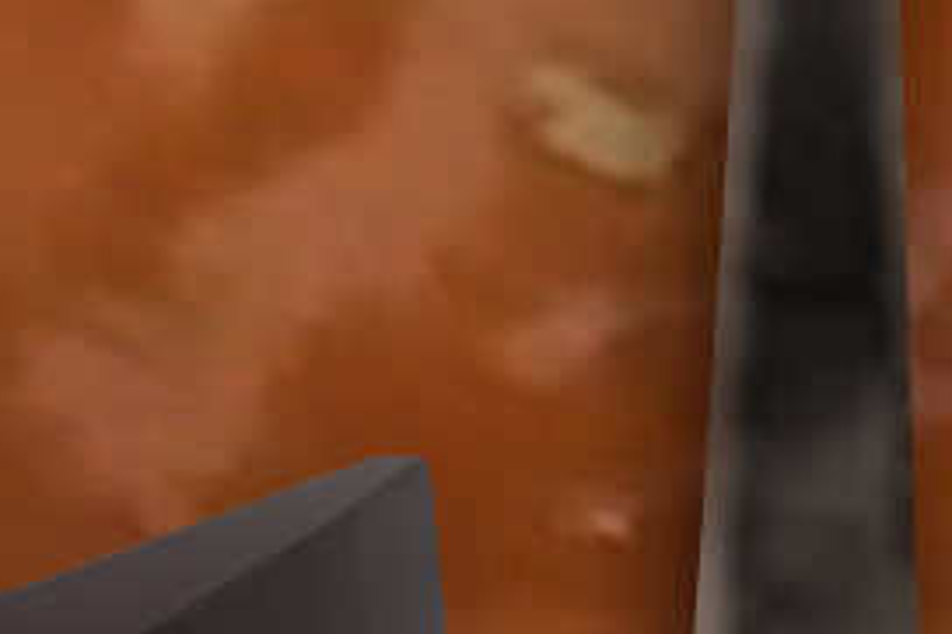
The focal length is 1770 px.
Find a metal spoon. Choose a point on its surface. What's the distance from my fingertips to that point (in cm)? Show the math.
Where the fingertips would meet: pixel (837, 572), depth ≈ 9.0 cm
Metal spoon: pixel (799, 544), depth ≈ 10.2 cm
Ahead = object depth - fingertip depth = 10.2 - 9.0 = 1.2 cm
Right of the fingertips ≈ -0.1 cm
Down from the fingertips ≈ -0.1 cm
Total distance = √(ahead² + right² + down²) = √(1.2² + (-0.1)² + (-0.1)²) = 1.2 cm
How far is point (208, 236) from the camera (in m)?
0.108
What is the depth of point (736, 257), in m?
0.095
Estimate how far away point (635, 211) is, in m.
0.107
